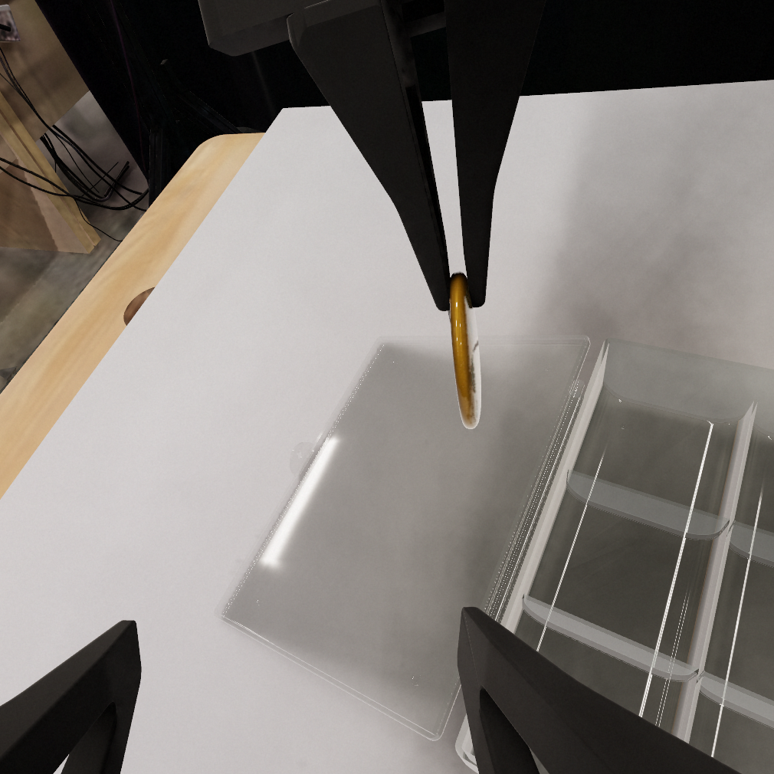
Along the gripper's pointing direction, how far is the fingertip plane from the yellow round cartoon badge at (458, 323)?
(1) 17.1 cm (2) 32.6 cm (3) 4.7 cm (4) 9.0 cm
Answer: (3)
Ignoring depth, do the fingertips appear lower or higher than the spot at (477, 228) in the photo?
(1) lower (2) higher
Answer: (1)
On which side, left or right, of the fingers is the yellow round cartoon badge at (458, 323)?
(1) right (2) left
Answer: (1)
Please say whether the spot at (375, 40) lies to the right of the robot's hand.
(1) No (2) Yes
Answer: (2)
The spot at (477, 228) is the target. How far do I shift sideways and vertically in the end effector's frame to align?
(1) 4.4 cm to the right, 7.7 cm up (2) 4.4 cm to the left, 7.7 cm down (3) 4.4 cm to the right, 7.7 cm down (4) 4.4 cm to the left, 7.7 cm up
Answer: (1)
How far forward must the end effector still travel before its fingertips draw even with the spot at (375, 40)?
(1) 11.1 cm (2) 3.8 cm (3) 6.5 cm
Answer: (2)
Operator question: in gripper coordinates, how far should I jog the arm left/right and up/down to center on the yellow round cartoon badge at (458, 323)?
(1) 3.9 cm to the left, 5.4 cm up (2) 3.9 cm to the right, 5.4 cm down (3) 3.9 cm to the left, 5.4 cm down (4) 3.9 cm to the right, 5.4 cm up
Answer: (4)
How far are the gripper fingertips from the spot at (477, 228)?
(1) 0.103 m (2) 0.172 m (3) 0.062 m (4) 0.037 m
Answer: (1)
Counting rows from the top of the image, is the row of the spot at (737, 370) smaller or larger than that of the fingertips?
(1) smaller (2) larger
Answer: (1)
